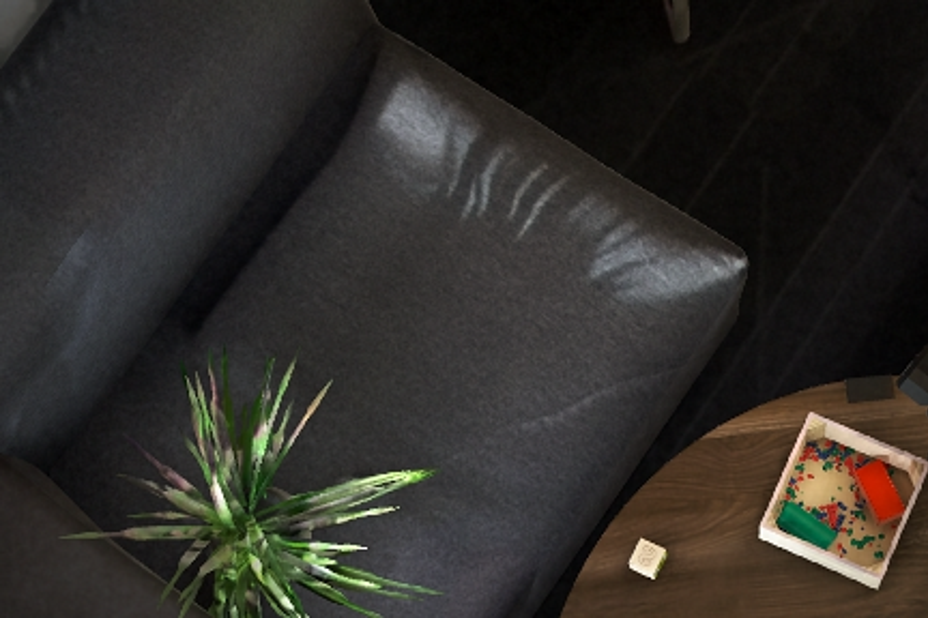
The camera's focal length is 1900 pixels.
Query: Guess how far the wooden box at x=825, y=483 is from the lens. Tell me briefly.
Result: About 1.99 metres.
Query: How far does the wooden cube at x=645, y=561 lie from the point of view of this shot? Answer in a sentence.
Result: It's about 1.95 metres away.
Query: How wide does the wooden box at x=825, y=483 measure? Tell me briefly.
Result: roughly 0.14 metres
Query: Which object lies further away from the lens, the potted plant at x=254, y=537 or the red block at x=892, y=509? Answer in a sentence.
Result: The potted plant is further away.
